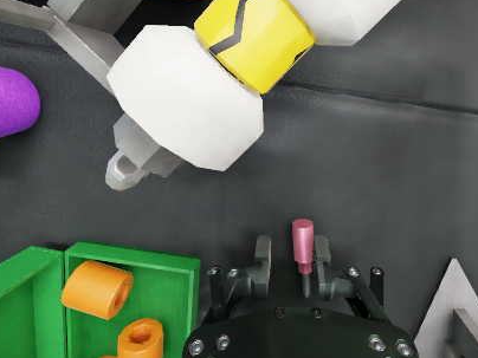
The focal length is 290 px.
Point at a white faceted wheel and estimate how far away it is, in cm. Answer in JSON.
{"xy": [183, 99], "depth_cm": 7.2}
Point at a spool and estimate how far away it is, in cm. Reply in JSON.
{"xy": [134, 345], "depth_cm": 20.3}
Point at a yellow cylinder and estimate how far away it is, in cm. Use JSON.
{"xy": [249, 27], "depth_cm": 7.7}
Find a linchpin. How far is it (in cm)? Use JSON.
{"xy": [299, 236], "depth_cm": 19.3}
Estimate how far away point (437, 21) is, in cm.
17.7
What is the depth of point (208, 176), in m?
0.21
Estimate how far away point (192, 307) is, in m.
0.21
